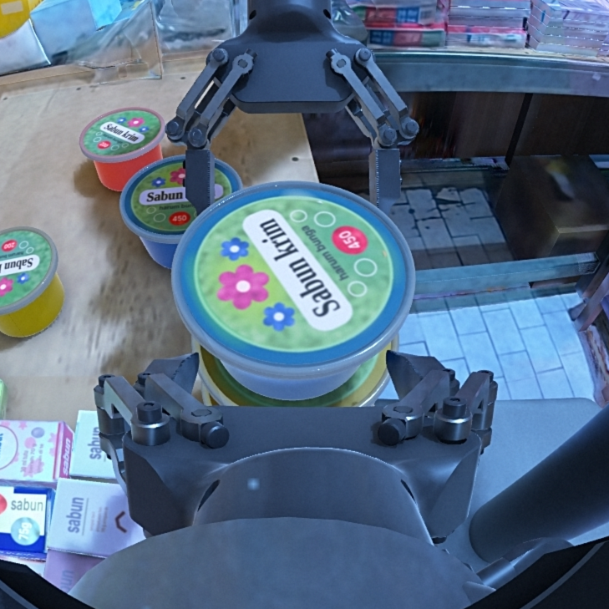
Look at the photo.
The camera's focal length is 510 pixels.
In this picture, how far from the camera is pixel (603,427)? About 18.7 in.
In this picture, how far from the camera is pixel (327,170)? About 70.1 in.
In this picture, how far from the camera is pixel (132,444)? About 4.7 in.
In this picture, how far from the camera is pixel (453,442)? About 5.1 in.
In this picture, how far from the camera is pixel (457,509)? About 4.8 in.
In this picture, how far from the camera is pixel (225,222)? About 9.7 in.
